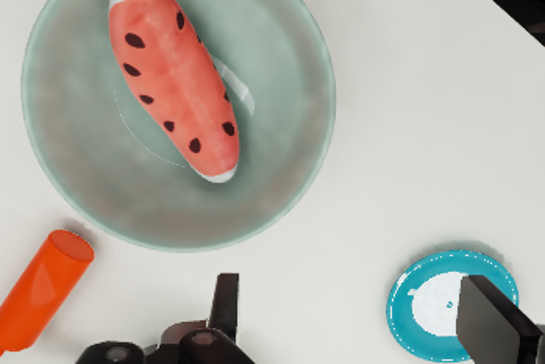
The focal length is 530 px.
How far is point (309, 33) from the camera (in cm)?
27.4
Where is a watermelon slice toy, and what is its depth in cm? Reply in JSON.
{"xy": [183, 67], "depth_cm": 29.9}
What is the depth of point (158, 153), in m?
0.357
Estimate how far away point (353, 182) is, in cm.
38.4
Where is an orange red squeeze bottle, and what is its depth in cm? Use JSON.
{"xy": [17, 311], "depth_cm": 37.0}
